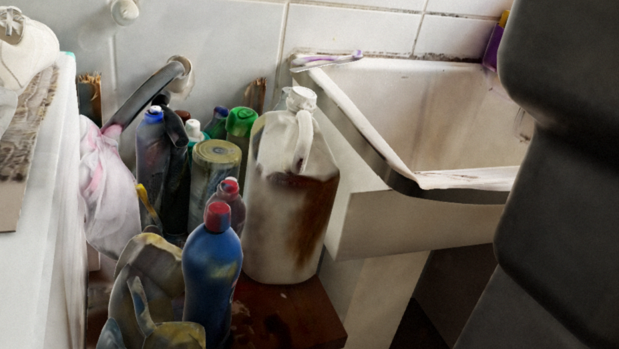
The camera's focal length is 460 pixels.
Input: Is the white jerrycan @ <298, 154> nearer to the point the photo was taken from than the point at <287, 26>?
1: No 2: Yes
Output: 2
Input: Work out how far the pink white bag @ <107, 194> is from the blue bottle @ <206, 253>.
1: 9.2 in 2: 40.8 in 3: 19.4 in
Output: 1
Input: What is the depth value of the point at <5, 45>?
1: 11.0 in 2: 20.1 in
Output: 2
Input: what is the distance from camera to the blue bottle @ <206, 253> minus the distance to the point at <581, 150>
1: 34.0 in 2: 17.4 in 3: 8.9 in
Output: 3
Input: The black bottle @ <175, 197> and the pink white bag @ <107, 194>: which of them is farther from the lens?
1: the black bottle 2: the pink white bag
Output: 1
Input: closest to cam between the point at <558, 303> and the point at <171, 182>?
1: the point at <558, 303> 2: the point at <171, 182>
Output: 1
